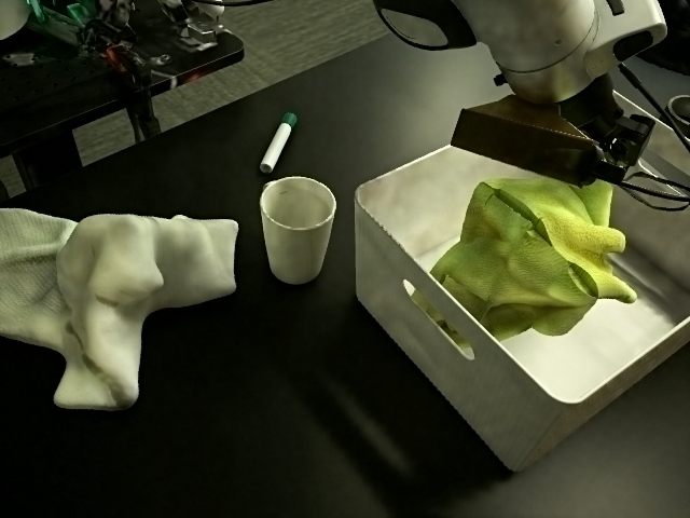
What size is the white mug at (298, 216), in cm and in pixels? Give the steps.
Physical span ≈ 12.4 cm
Endpoints: (298, 176), (298, 284)
Apparent span = 284 - 176 = 108 px
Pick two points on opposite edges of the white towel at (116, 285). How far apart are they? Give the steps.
Physical span ≈ 19.3 cm
Endpoints: (111, 411), (119, 214)
Apparent span = √((119 - 111)² + (411 - 214)²) = 197 px
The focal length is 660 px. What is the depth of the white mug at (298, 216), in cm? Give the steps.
Distance = focal length · physical span / apparent span = 660 · 12.4 / 108 = 75.8 cm
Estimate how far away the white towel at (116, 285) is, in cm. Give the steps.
Distance = focal length · physical span / apparent span = 660 · 19.3 / 197 = 64.7 cm
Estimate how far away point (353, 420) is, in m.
0.67
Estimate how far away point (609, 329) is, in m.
0.77
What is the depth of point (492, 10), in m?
0.48
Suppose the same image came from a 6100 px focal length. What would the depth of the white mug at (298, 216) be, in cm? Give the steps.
Distance = focal length · physical span / apparent span = 6100 · 12.4 / 108 = 700.4 cm
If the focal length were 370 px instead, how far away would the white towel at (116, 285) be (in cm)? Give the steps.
Distance = focal length · physical span / apparent span = 370 · 19.3 / 197 = 36.2 cm
